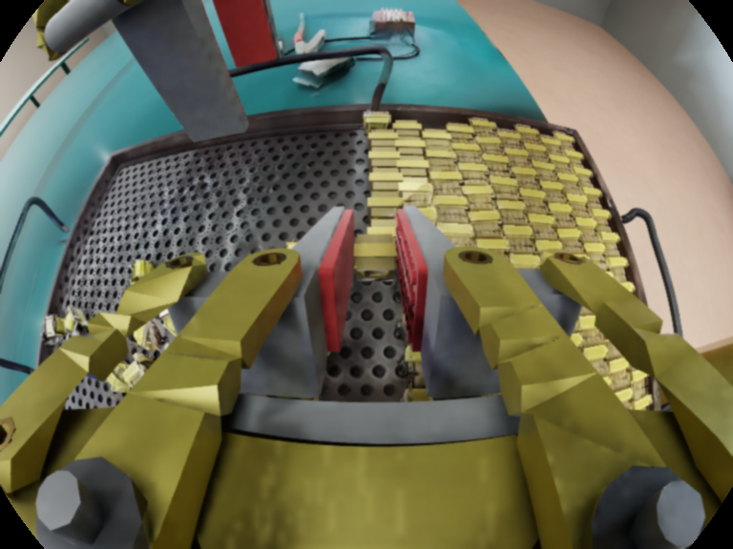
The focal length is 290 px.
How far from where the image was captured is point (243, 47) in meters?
0.10

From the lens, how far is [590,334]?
0.369 ft

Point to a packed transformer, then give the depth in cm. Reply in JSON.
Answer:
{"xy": [453, 176], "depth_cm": 14.6}

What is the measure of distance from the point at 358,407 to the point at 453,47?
1.187 feet

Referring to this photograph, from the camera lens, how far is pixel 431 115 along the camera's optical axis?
6.80 inches

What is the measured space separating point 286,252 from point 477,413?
4.0 cm

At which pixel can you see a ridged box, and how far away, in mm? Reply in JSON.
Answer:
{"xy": [402, 25], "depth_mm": 223}

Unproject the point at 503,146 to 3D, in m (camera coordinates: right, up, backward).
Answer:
(0.087, 0.081, -0.158)

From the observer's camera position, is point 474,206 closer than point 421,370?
No

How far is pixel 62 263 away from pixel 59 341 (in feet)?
0.20

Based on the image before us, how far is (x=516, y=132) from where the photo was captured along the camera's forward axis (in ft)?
0.54

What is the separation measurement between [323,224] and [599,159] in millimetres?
1794

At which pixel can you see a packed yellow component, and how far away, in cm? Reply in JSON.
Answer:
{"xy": [387, 137], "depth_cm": 15.8}

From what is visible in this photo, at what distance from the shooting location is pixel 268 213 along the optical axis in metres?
0.16

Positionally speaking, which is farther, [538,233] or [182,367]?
[538,233]

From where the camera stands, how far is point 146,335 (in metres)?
0.12

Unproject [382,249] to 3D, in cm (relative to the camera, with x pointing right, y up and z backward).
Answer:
(0.6, 0.9, -10.9)

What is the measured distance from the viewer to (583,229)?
13.4 centimetres

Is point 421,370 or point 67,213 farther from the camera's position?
point 67,213

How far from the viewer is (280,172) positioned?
0.17 m
